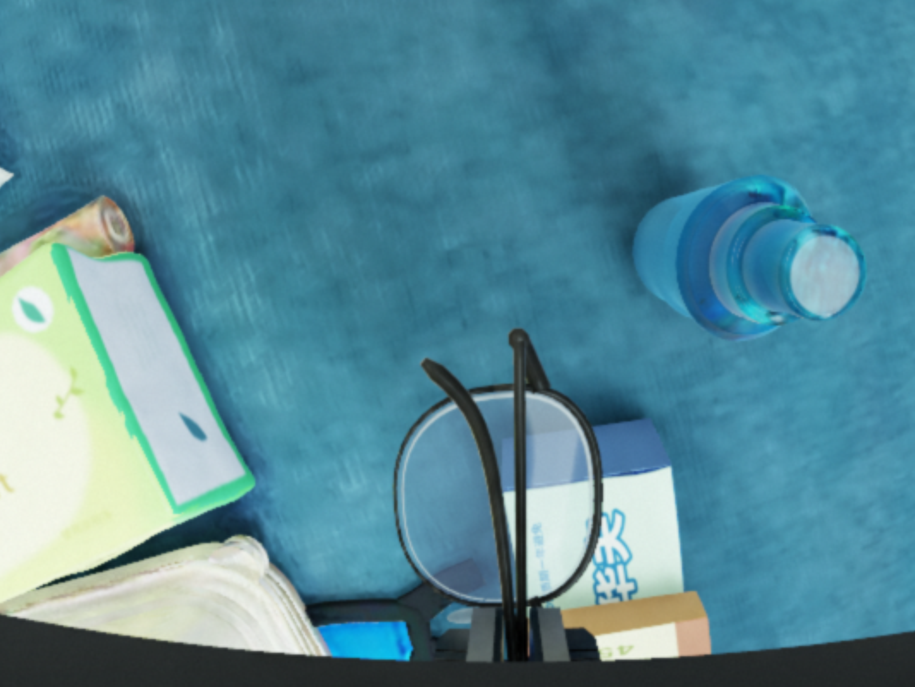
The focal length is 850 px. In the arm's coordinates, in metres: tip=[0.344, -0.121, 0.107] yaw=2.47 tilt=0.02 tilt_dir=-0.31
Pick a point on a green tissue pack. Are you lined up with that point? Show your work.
Green tissue pack: at (45, 480)
Where the gripper would land: (519, 525)
Offset right in the image ≈ -0.153 m
Offset up in the image ≈ 0.013 m
Image right, in the arm's axes = (cos(yaw), sin(yaw)) = (cos(2.47), sin(2.47)) = (-0.783, 0.622)
Image up, in the arm's axes = (-sin(yaw), cos(yaw)) = (-0.622, -0.783)
Move = offset right × image right + offset up × image up = -0.153 × (-0.783, 0.622) + 0.013 × (-0.622, -0.783) = (0.112, -0.105) m
Target = tip + move = (0.344, -0.121) + (0.112, -0.105) = (0.456, -0.226) m
Length of the move = √(0.112² + (-0.105)²) = 0.154 m
Lined up (within 0.02 m)? 0.154 ≥ 0.02, so no
